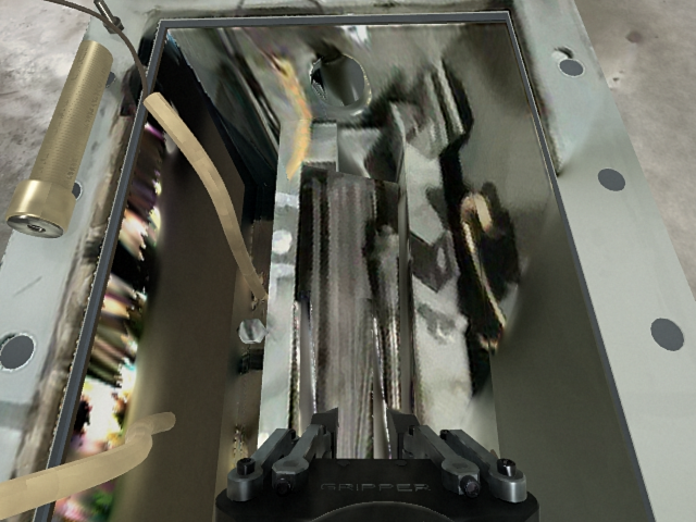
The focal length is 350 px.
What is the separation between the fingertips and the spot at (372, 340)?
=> 4.4 cm
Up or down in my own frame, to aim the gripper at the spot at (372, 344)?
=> up
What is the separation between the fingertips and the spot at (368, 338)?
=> 4.5 cm
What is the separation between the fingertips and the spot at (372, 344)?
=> 4.2 cm
